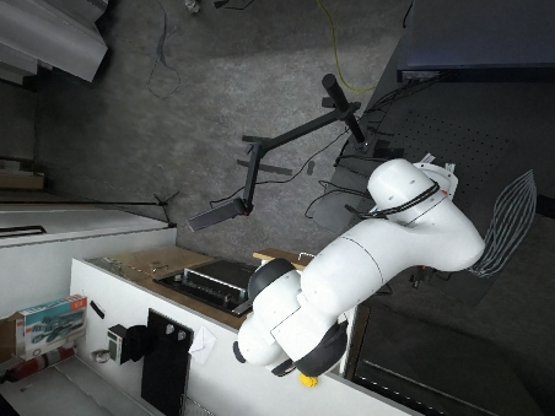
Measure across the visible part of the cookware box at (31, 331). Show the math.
Actual span ~ 25.5 cm
Edge pixels: (25, 309), (38, 355)
Span in pixels = sqrt((38 - 25)**2 + (355 - 309)**2) = 48 px
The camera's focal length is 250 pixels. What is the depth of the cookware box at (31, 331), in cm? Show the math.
Distance = focal length * actual span / span in pixels = 250 * 25.5 / 48 = 132.8 cm
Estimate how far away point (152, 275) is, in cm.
153.7
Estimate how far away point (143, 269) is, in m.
1.61
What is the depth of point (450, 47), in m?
0.63
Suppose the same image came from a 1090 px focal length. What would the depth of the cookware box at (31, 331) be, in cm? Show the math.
Distance = focal length * actual span / span in pixels = 1090 * 25.5 / 48 = 579.1 cm
